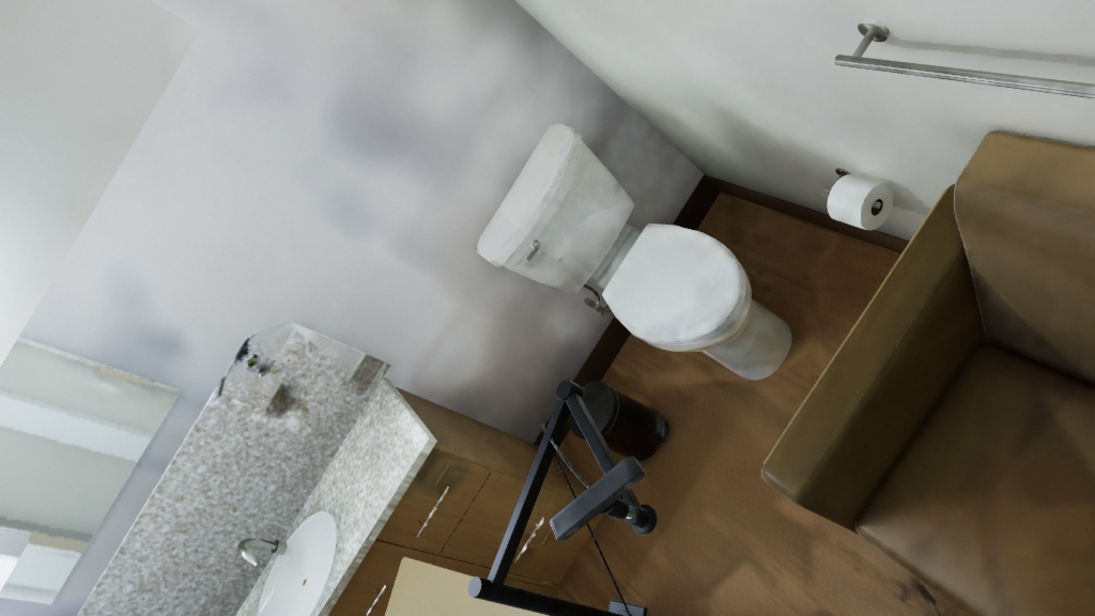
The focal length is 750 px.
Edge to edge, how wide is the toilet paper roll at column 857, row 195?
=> about 0.5 ft
